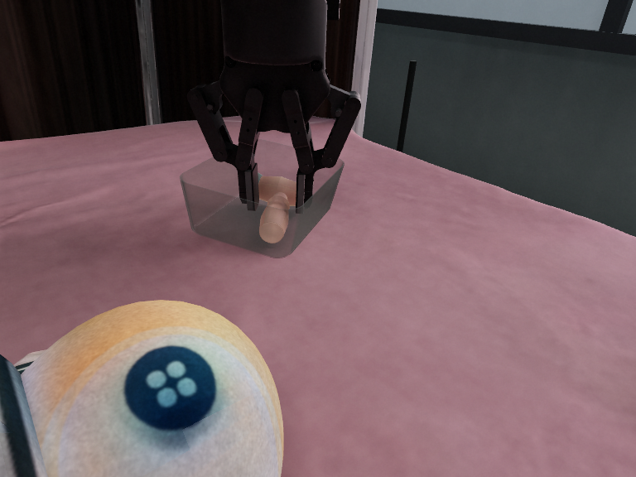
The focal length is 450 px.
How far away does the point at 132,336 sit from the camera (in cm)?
13.8

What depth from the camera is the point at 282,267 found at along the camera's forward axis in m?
0.354

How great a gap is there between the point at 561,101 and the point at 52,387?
1.969 m

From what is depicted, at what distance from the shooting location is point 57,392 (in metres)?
0.124

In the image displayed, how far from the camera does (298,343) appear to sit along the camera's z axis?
281mm

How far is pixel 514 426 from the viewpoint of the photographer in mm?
236

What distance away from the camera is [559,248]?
409mm

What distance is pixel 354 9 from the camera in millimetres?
786

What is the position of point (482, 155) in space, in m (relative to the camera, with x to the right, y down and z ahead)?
(0.733, -0.371, 2.028)

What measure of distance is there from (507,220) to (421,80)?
1.868 m

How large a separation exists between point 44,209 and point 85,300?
16.1cm

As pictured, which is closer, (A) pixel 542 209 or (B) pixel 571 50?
(A) pixel 542 209

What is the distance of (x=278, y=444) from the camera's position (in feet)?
0.495

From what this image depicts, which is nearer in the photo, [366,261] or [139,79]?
[366,261]

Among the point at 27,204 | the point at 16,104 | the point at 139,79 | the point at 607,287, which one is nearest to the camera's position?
the point at 607,287

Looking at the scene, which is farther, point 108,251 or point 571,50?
point 571,50

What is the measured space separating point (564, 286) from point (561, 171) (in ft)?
5.462

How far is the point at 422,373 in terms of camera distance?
0.870 feet

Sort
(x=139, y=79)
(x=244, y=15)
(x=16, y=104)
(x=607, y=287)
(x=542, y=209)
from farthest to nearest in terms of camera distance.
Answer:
(x=139, y=79), (x=16, y=104), (x=542, y=209), (x=607, y=287), (x=244, y=15)

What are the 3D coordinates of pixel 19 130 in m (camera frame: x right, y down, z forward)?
(-0.429, -0.155, 0.654)

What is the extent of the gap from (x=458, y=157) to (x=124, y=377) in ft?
7.074

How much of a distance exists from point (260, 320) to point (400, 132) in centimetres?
147.4

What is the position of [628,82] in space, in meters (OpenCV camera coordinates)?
(1.061, -0.534, 1.557)
